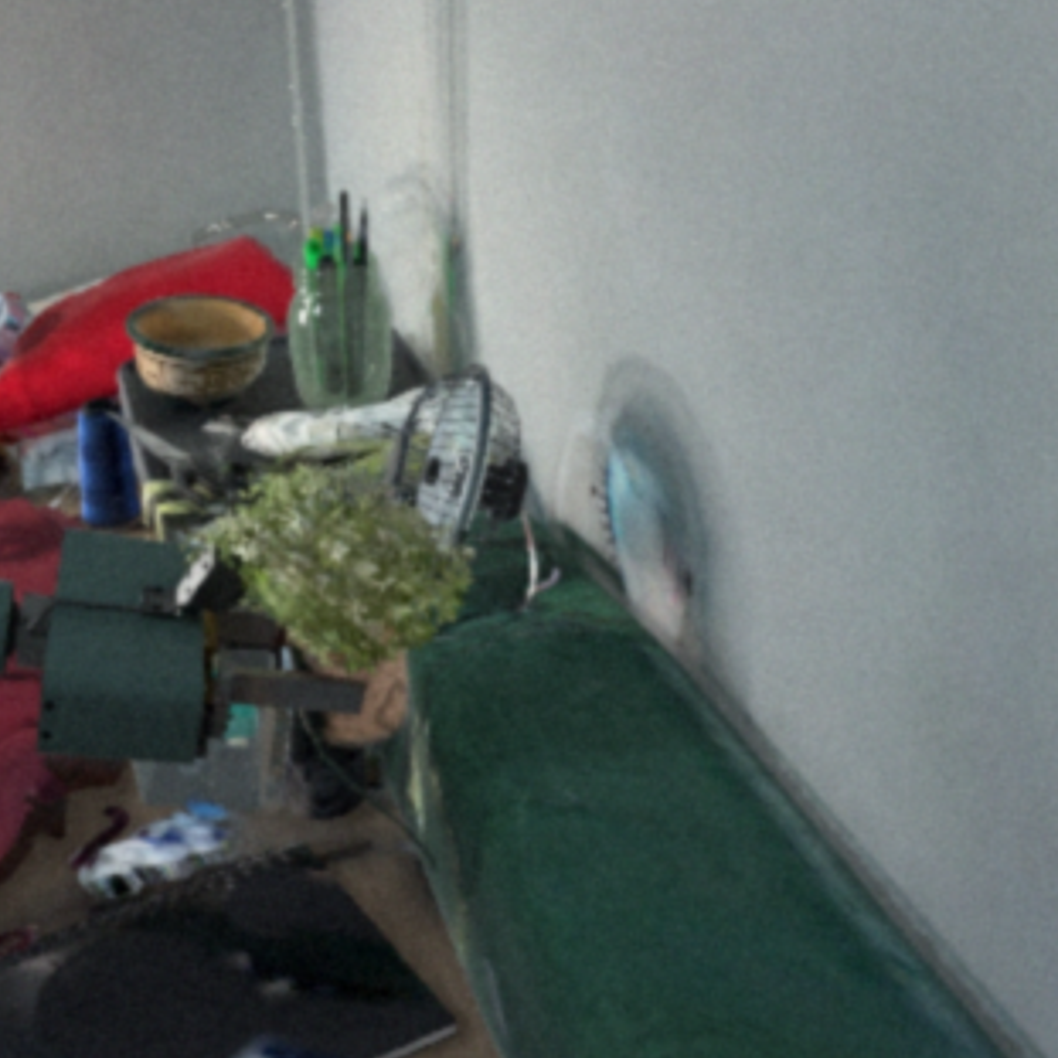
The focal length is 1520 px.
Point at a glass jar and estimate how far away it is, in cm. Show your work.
Location: (324, 341)
Opposite edges: (290, 331), (391, 331)
Size in pixels = 391 - 290 = 101 px
Real size ≈ 8.1 cm
Depth = focal length * real size / size in pixels = 1520 * 8.1 / 101 = 121.9 cm
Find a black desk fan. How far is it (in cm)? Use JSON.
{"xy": [460, 443], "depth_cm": 89.2}
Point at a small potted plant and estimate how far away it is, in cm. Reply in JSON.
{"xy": [352, 556], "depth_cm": 71.6}
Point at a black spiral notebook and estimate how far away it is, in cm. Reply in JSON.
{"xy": [185, 971], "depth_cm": 88.7}
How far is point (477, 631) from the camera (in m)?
0.90
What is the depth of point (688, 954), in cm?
65.2
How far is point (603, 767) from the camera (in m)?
0.78
